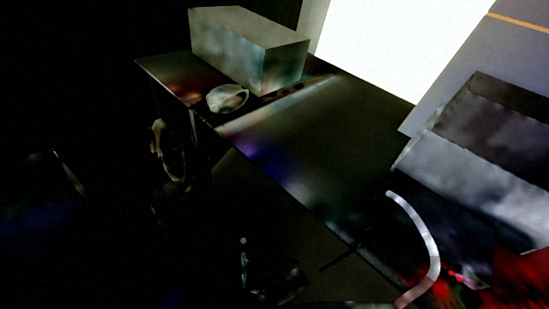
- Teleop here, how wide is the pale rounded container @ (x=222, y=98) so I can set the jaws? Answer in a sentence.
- Side to side, the width of the pale rounded container @ (x=222, y=98) is about 12.4 centimeters.
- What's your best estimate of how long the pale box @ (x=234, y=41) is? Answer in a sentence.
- The longest side of the pale box @ (x=234, y=41) is approximately 45.5 centimeters.
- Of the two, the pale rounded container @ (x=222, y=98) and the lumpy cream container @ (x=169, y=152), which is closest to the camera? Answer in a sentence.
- The pale rounded container @ (x=222, y=98) and the lumpy cream container @ (x=169, y=152) differ in depth, and the closer of them is the pale rounded container.
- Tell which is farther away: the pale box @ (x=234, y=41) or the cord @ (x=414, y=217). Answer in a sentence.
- Ranking the pale box @ (x=234, y=41) and the cord @ (x=414, y=217) by depth, the farther comes out as the pale box.
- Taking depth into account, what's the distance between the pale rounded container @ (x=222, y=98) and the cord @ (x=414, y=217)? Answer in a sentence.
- Taking depth into account, the pale rounded container @ (x=222, y=98) and the cord @ (x=414, y=217) are 54.6 centimeters apart.
